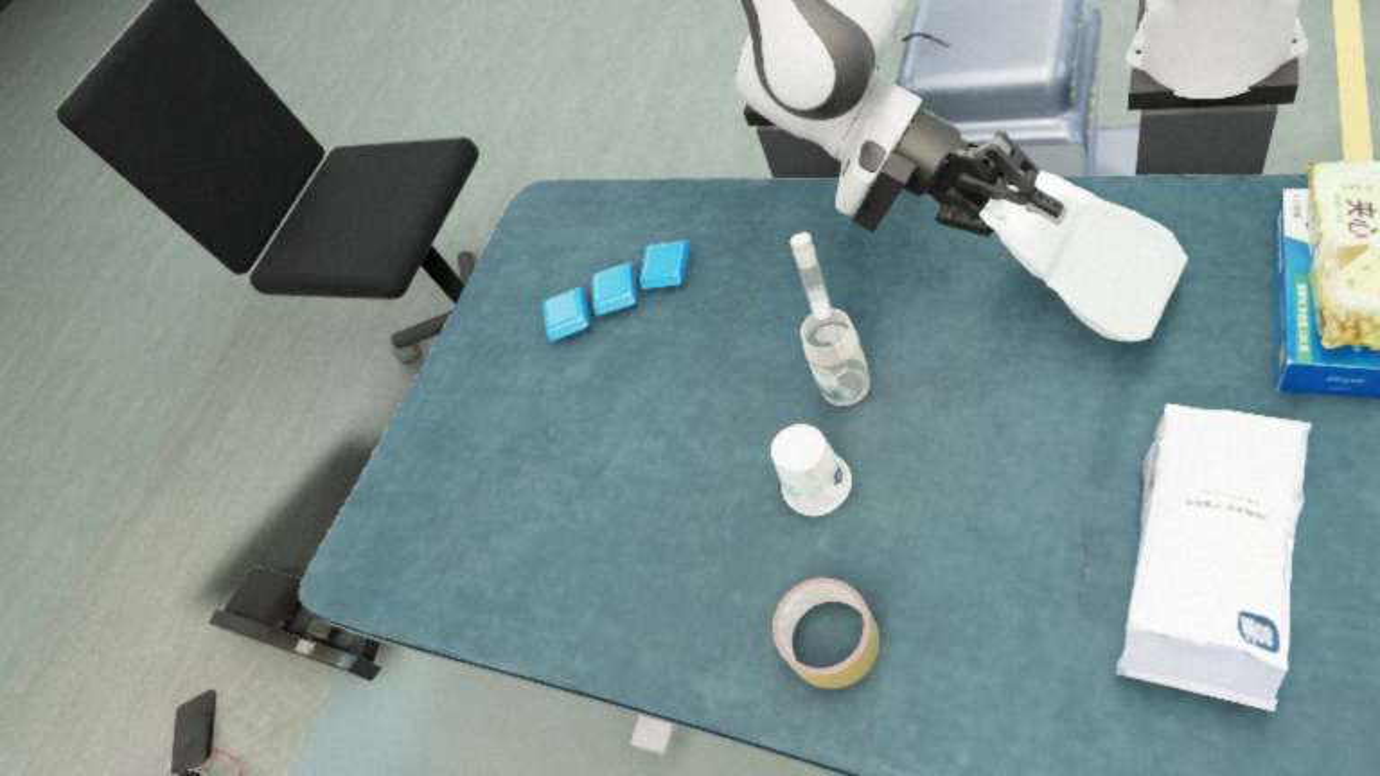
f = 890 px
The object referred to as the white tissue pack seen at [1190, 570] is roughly 23 cm long.
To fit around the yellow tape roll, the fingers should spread 9 cm.
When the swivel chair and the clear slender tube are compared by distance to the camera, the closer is the clear slender tube.
